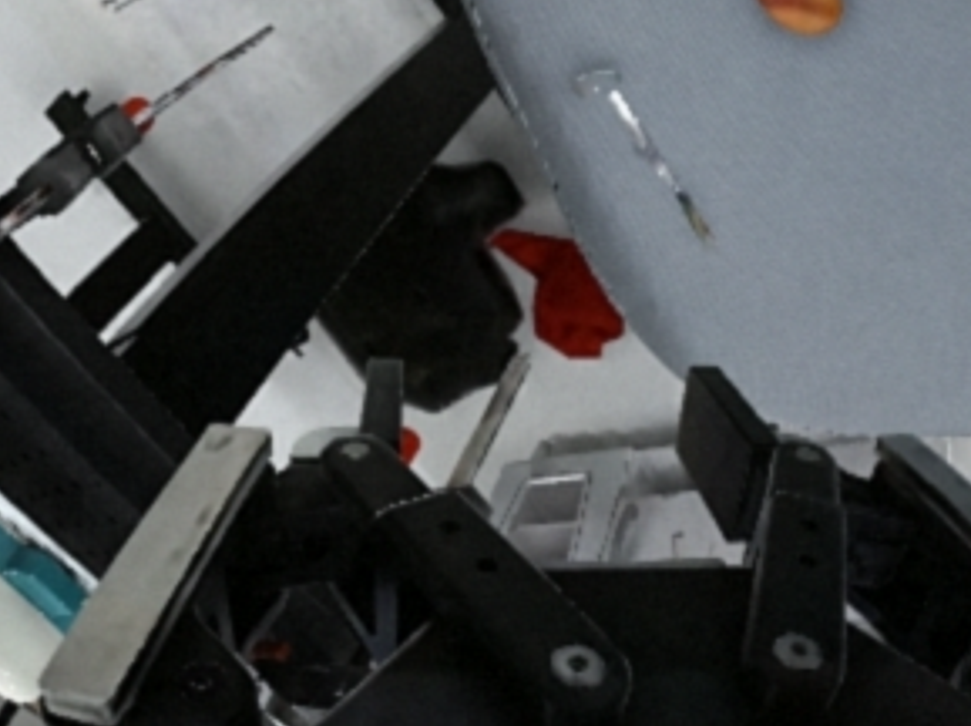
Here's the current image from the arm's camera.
Input: Horizontal alignment with the point at x=616, y=230 requires moving which way, left or right?
(a) left (b) right
Output: b
Input: Horizontal alignment with the point at x=45, y=314 requires moving which way, left or right?
(a) left (b) right
Output: a
Input: In the approach direction, what's the distance between the fingertips and the point at x=616, y=230?
(a) 26.7cm (b) 55.3cm
Output: a
